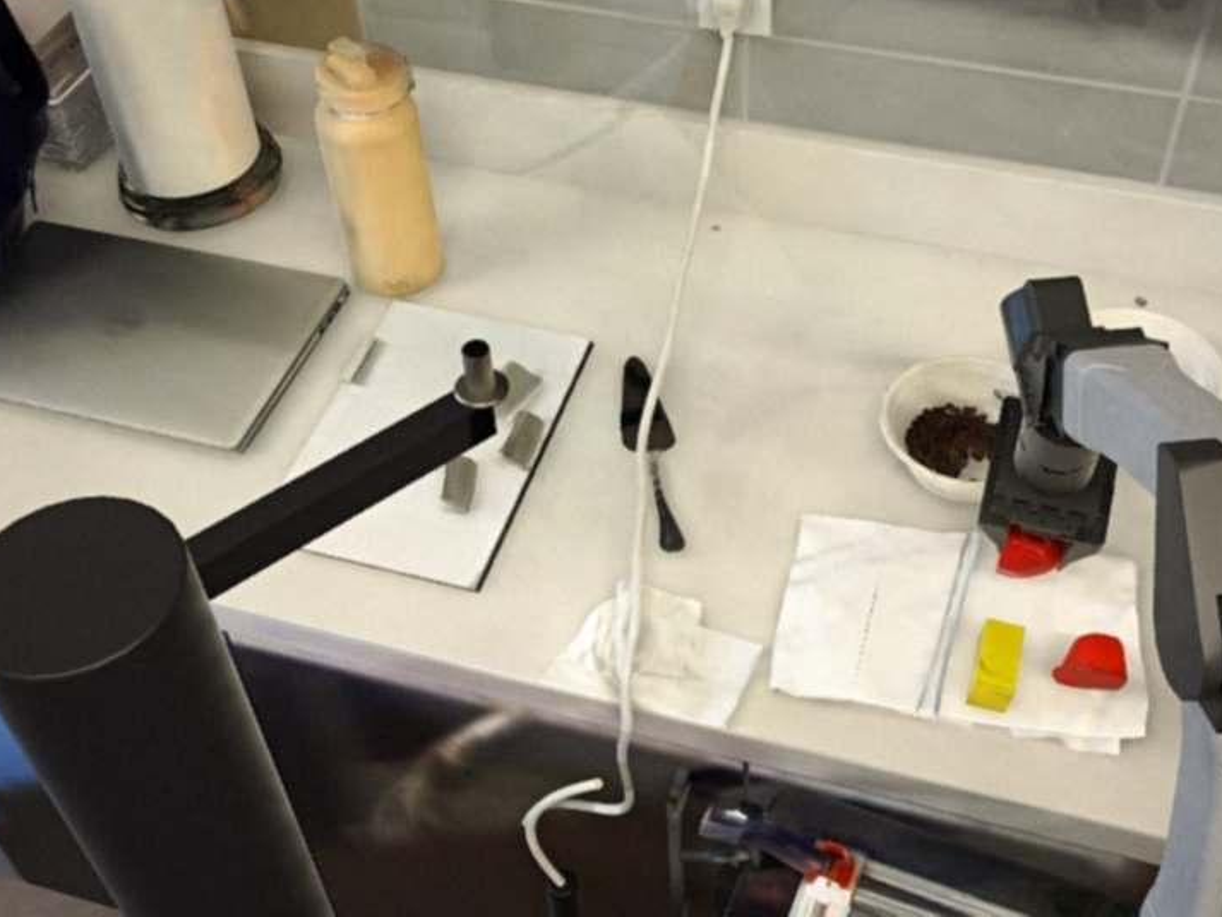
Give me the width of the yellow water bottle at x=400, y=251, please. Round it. 0.1 meters
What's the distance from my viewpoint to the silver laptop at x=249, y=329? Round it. 1.4 meters
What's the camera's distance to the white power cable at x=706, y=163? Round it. 1.4 meters
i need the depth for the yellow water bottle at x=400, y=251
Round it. 1.4 meters
